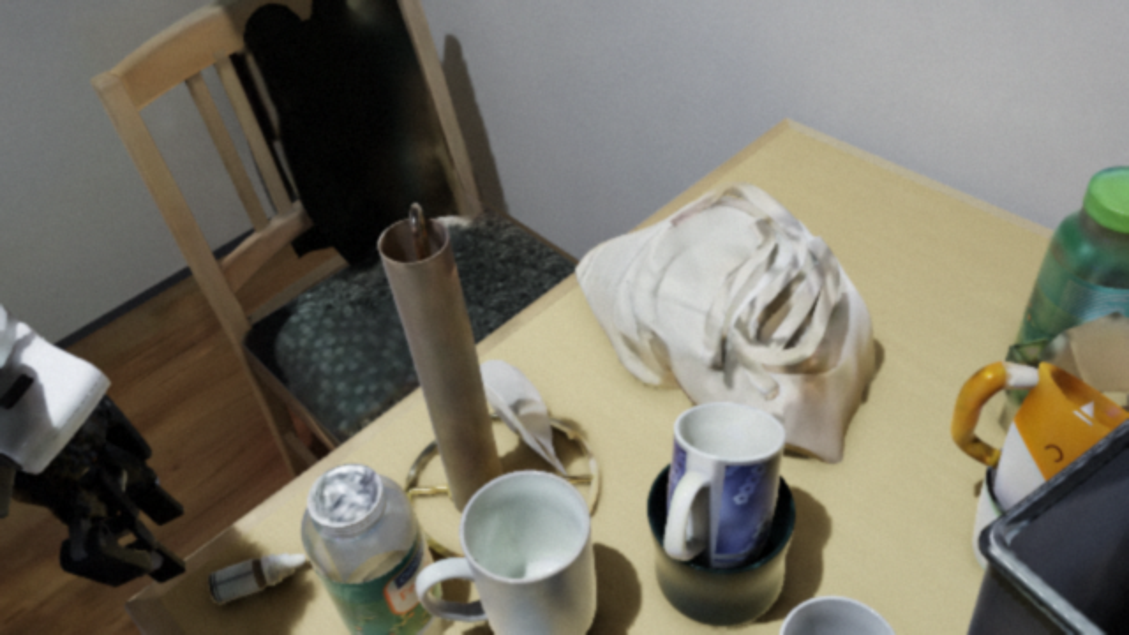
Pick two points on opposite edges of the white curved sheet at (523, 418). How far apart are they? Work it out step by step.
Actual size: about 3.9 cm
Opposite edges: (510, 430), (543, 402)
Size in pixels = sqrt((543 - 510)^2 + (430 - 402)^2) = 43 px
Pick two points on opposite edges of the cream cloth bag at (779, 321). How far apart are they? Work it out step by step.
Actual size: about 27.8 cm
Opposite edges: (606, 241), (874, 365)
Size in pixels = sqrt((874 - 606)^2 + (365 - 241)^2) = 295 px
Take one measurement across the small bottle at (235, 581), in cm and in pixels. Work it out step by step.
Actual size: about 4.2 cm
Opposite edges: (210, 590), (262, 572)
Size in pixels = sqrt((262 - 210)^2 + (590 - 572)^2) = 55 px
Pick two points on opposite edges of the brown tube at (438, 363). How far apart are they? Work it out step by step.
Actual size: about 4.5 cm
Opposite edges: (416, 371), (478, 352)
Size in pixels = sqrt((478 - 416)^2 + (371 - 352)^2) = 65 px
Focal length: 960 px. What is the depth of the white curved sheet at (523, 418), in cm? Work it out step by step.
Depth = focal length * actual size / size in pixels = 960 * 3.9 / 43 = 87.1 cm
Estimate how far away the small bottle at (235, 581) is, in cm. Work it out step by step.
Depth = focal length * actual size / size in pixels = 960 * 4.2 / 55 = 73.3 cm
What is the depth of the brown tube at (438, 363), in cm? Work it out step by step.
Depth = focal length * actual size / size in pixels = 960 * 4.5 / 65 = 66.5 cm
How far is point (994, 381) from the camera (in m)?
0.656
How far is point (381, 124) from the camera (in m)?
1.497
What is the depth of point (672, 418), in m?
0.864
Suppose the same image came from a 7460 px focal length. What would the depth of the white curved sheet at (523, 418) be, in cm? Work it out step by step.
Depth = focal length * actual size / size in pixels = 7460 * 3.9 / 43 = 676.6 cm
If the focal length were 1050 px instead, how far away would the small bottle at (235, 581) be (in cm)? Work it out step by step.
Depth = focal length * actual size / size in pixels = 1050 * 4.2 / 55 = 80.2 cm
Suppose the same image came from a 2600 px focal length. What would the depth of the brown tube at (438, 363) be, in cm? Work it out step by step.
Depth = focal length * actual size / size in pixels = 2600 * 4.5 / 65 = 180.0 cm
